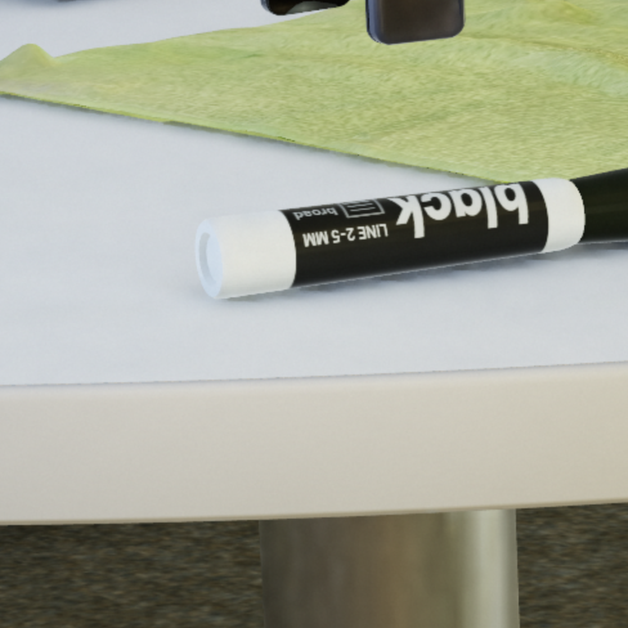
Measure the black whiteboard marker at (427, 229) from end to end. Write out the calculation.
Physical size ≈ 9.3 cm
Edge pixels: (195, 261), (584, 209)
Size in the image = √((584 − 195)² + (261 − 209)²) = 392 px
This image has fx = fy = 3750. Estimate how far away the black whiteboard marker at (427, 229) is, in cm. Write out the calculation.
Distance from the camera = focal length × physical size ÷ size in the image = 3750 × 9.3 ÷ 392 = 89.0 cm
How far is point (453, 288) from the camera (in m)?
0.850
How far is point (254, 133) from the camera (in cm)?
104.6
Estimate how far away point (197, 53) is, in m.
1.178
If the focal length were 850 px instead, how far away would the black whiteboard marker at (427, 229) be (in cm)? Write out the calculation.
Distance from the camera = focal length × physical size ÷ size in the image = 850 × 9.3 ÷ 392 = 20.2 cm
